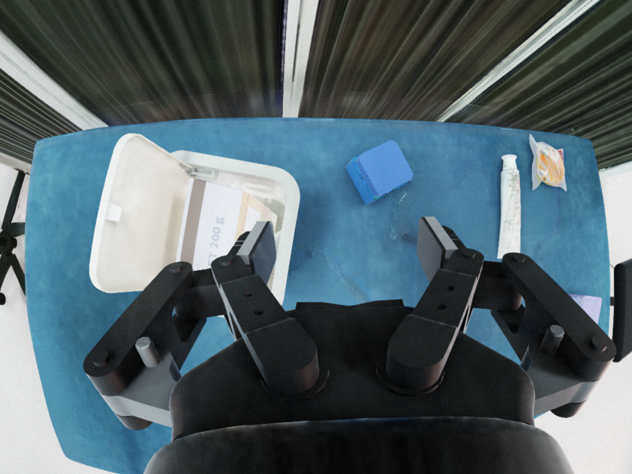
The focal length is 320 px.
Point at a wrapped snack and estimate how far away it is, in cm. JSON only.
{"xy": [552, 166], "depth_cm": 51.1}
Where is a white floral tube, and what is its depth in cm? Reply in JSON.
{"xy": [506, 228], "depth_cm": 48.5}
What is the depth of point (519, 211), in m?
0.490
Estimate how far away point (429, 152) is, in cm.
49.3
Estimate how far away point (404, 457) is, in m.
0.021
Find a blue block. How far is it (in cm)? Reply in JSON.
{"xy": [380, 160], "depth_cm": 40.9}
